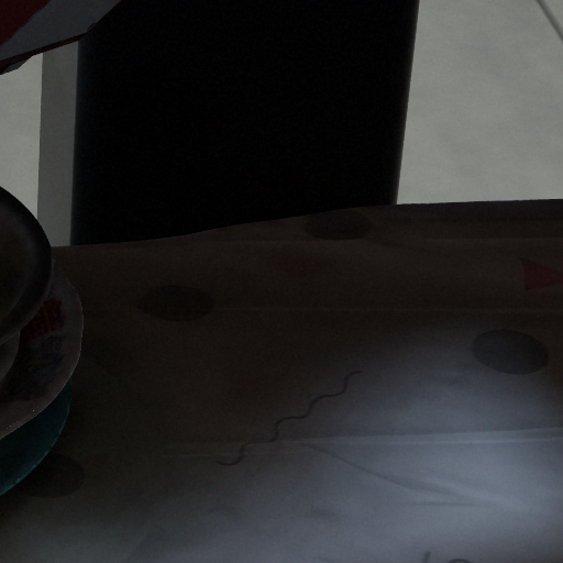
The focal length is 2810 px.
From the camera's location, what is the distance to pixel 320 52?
1345mm

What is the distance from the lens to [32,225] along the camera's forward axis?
1067 millimetres

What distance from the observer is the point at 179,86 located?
4.400 ft

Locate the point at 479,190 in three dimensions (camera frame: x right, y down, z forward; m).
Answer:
(0.192, -0.088, 2.719)

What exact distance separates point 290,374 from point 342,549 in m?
0.113

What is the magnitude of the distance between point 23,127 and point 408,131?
15.11 inches

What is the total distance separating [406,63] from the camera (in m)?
1.363

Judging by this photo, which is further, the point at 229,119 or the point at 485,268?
the point at 229,119

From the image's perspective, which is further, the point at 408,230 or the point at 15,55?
the point at 408,230

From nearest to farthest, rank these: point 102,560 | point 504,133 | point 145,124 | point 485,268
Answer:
point 102,560 → point 485,268 → point 145,124 → point 504,133

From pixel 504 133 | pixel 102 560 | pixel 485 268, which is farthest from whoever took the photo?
pixel 504 133

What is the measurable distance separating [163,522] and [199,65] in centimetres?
36.3

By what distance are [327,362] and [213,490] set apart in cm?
10.1

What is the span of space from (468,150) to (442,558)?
5.842 ft

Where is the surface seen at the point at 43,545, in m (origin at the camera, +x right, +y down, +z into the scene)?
(-0.086, 0.095, 1.013)

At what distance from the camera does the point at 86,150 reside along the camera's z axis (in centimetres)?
135.8

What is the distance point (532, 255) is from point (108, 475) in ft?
0.814

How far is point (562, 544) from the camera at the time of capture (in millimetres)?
1037

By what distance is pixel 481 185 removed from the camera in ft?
8.951

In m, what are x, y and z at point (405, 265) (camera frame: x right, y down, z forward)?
(0.053, -0.007, 1.194)

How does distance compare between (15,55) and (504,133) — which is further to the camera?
(504,133)

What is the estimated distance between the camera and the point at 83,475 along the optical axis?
1.051 meters

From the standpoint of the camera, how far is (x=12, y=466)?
1.046 metres
